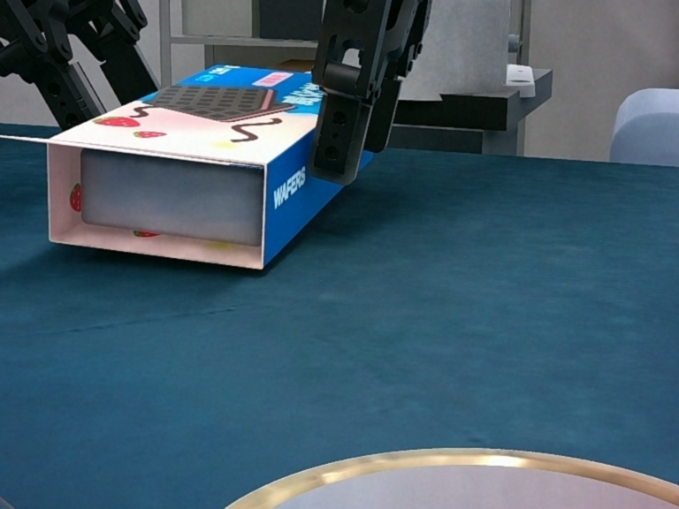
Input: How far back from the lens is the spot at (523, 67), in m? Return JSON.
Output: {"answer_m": 1.060}
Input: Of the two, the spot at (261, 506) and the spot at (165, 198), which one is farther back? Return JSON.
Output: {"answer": "spot at (165, 198)"}
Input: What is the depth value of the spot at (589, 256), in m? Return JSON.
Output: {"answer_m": 0.543}
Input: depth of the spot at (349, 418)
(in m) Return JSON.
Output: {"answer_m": 0.360}
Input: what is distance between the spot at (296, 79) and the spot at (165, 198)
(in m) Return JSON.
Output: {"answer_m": 0.172}
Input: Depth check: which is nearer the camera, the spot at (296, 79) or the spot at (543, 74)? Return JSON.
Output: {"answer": "spot at (296, 79)"}
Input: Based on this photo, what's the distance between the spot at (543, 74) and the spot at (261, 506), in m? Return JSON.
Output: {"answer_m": 0.885}
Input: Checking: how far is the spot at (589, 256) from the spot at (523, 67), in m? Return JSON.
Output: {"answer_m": 0.545}
